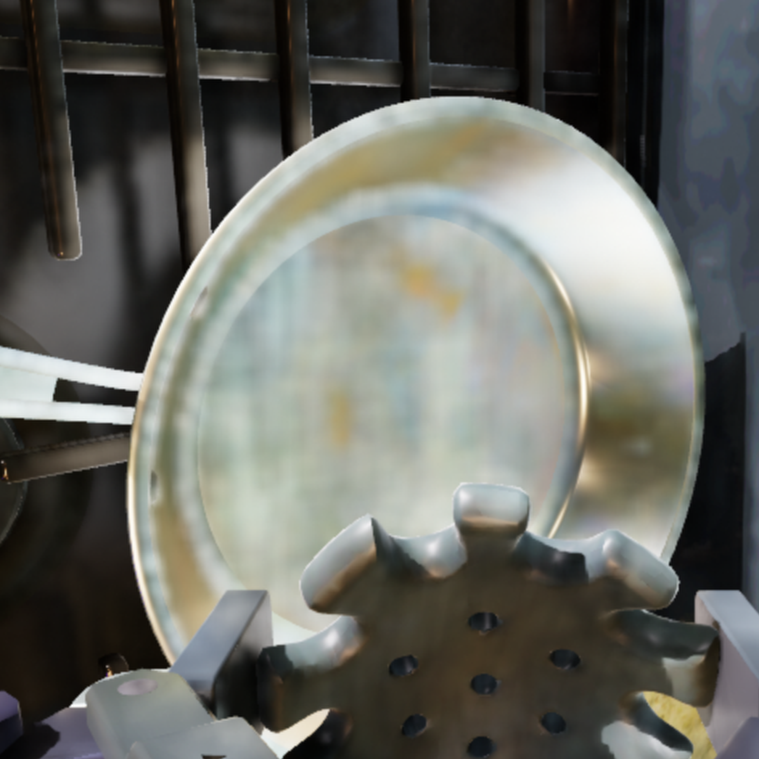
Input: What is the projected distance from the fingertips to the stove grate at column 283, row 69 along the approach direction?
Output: about 0.222 m
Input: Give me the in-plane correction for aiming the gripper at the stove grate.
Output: left 0.072 m; up 0.138 m
